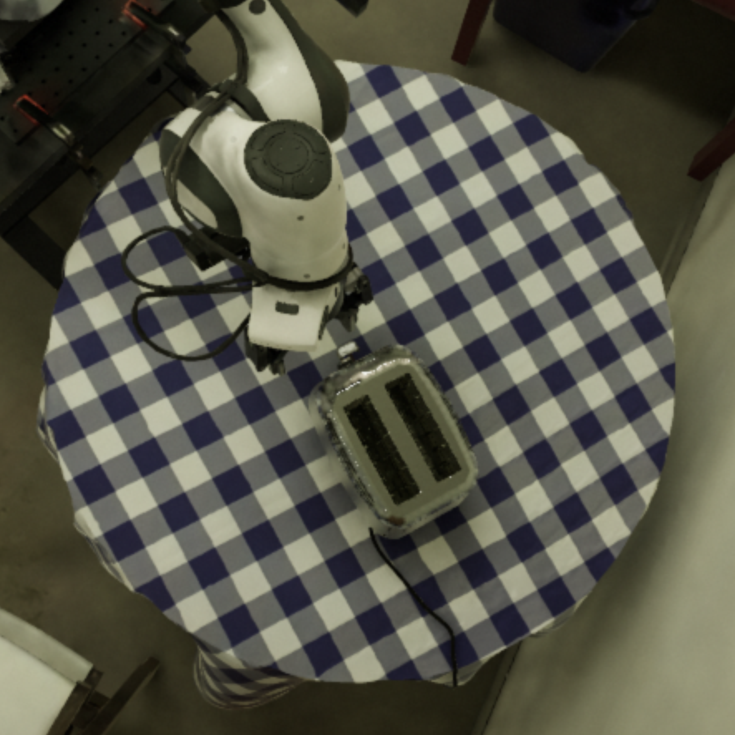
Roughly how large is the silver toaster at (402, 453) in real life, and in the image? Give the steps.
Actual span: about 25.0 cm
Edge pixels: (341, 345), (437, 516)
Span in pixels = sqrt((437 - 341)^2 + (516 - 345)^2) = 196 px
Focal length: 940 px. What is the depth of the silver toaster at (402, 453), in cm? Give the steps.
Distance = focal length * actual span / span in pixels = 940 * 25.0 / 196 = 119.9 cm
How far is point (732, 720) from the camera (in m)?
1.042
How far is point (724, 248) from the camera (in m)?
1.874
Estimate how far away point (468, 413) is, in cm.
136.2
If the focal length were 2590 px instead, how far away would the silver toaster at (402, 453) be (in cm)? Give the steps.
Distance = focal length * actual span / span in pixels = 2590 * 25.0 / 196 = 330.4 cm
